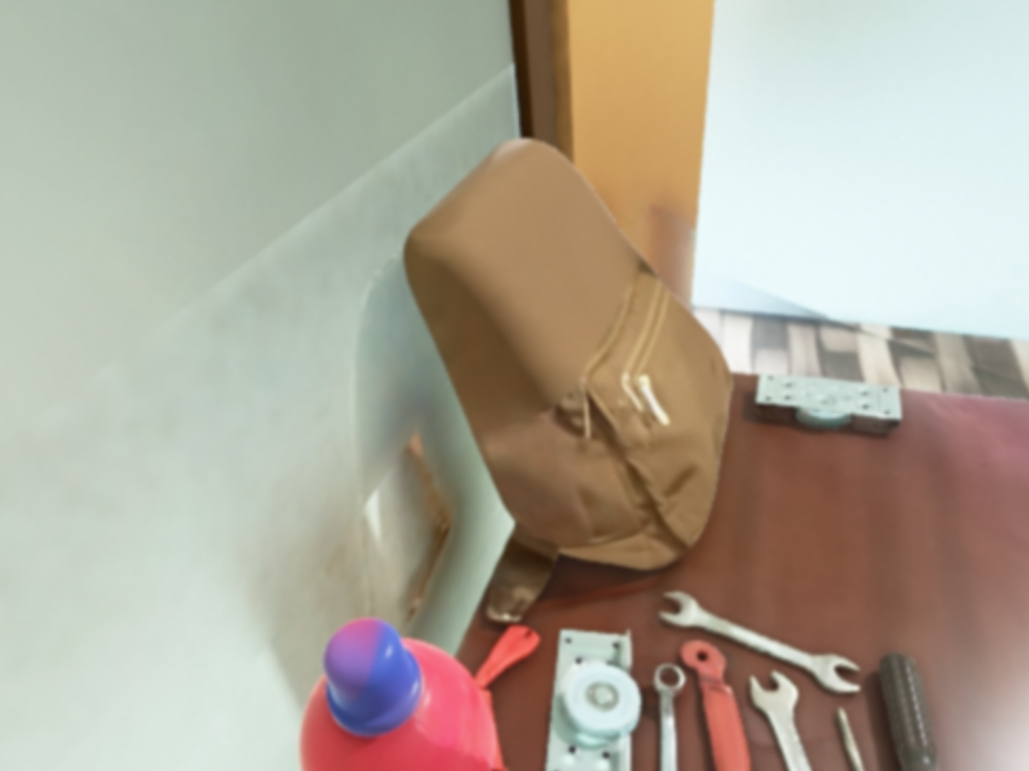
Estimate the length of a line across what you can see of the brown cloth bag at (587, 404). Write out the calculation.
True size ≈ 34.9 cm
Edges: (525, 139), (625, 565)
Size in pixels = √((625 − 525)² + (565 − 139)²) = 438 px
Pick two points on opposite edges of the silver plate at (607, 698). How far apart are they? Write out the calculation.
True size ≈ 5.6 cm
Edges: (552, 709), (638, 718)
Size in pixels = √((638 − 552)² + (718 − 709)²) = 86 px
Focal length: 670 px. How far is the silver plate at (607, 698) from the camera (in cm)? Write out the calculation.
Depth = focal length × true size / size in pixels = 670 × 5.6 / 86 = 43.6 cm
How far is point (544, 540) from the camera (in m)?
0.527
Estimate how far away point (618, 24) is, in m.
0.751
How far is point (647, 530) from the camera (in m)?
0.495
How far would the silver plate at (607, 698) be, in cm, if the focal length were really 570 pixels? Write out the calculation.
Depth = focal length × true size / size in pixels = 570 × 5.6 / 86 = 37.1 cm
